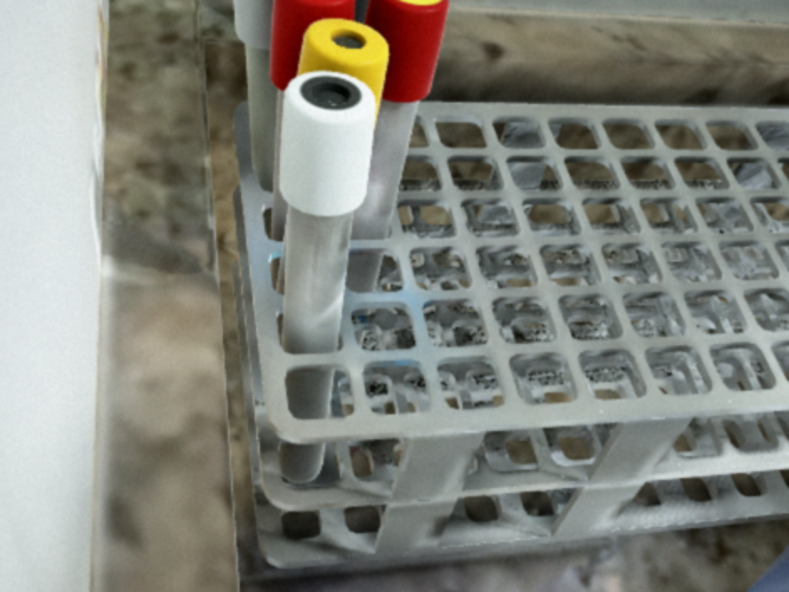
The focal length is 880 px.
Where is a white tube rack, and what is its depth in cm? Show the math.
Pixel: (714, 312)
Edges: (584, 106), (584, 538)
Apparent size = 538 - 106 = 432 px
Physical size ≈ 12.0 cm
Depth = focal length × physical size / apparent size = 880 × 12.0 / 432 = 24.4 cm
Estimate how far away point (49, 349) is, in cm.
11.1
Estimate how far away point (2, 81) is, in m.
0.090
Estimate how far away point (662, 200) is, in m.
0.234
